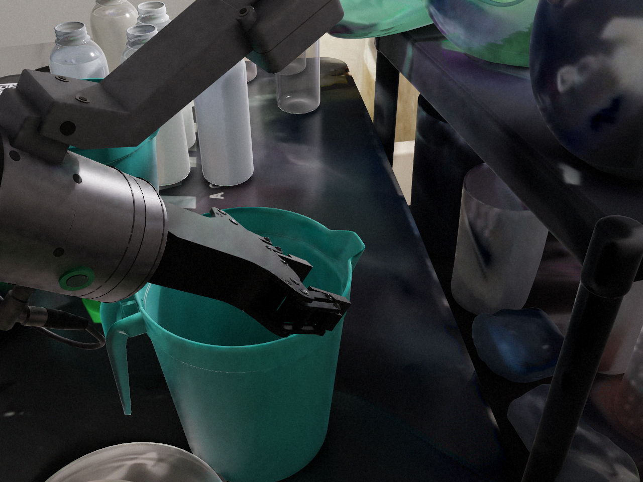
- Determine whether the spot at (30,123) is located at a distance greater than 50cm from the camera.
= No.
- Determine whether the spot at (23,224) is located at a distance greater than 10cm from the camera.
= Yes.
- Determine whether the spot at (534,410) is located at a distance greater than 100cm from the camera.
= No.
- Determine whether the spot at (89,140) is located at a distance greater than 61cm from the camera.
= No.
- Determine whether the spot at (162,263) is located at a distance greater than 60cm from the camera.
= No.
